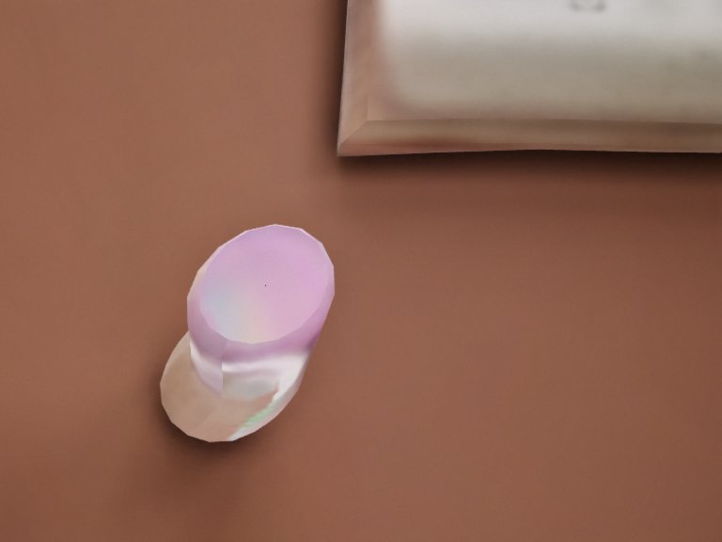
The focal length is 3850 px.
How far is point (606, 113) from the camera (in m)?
0.644
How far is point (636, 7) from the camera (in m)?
0.650
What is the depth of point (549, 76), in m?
0.646
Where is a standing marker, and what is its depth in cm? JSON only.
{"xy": [227, 364], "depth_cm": 58.0}
